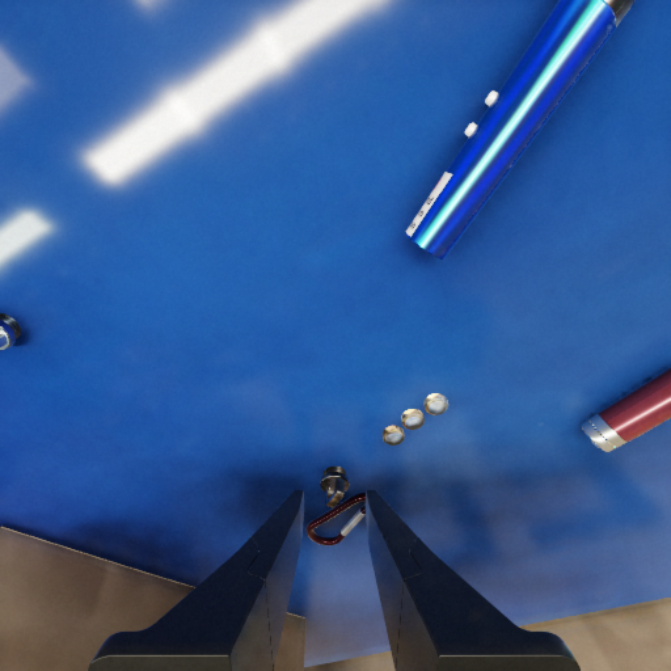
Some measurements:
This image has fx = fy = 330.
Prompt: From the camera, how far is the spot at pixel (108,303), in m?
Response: 0.107 meters

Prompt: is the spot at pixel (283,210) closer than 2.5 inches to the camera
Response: no

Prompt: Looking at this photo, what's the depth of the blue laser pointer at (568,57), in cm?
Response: 6.6 centimeters

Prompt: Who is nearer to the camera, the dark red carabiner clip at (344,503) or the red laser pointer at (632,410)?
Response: the red laser pointer

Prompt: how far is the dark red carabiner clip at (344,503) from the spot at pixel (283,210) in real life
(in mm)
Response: 132 millimeters

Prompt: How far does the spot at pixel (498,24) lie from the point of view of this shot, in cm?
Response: 7.3 centimeters

